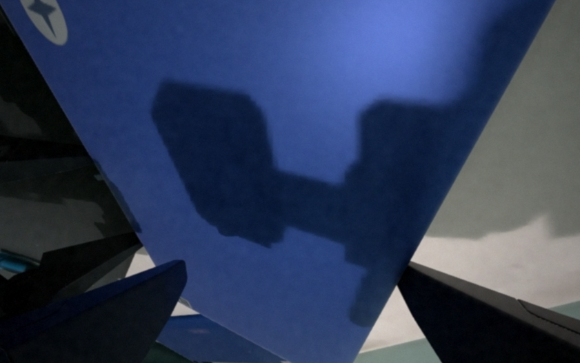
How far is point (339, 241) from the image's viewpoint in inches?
3.18

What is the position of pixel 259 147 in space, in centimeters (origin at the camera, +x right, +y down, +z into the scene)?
(-1.0, -1.1, 7.0)

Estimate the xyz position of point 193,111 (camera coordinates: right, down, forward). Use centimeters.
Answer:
(-3.2, -2.3, 7.3)

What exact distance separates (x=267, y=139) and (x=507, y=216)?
0.155 metres

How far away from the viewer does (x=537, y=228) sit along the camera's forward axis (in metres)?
0.136

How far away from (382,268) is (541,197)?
0.115 metres

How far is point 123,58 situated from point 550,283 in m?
0.283

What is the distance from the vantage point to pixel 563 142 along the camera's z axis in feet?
0.344

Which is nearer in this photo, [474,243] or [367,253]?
[367,253]

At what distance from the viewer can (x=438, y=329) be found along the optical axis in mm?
69

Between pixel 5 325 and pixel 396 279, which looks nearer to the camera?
pixel 5 325

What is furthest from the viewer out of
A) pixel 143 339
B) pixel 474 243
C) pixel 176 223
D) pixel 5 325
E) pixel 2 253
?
pixel 2 253

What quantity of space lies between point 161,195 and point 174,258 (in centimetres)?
6.5

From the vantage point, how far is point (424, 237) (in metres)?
0.155

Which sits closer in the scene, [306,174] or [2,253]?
[306,174]

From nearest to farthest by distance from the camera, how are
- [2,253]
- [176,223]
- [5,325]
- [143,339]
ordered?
[5,325] → [143,339] → [176,223] → [2,253]

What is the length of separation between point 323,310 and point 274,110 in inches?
4.00

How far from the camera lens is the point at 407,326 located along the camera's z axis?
0.234 m

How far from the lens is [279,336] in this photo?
0.160m

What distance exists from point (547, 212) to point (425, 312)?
120mm

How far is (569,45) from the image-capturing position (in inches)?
3.29

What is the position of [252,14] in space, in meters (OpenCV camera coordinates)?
(-0.009, -0.038, 0.050)

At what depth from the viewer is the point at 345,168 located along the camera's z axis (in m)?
0.063
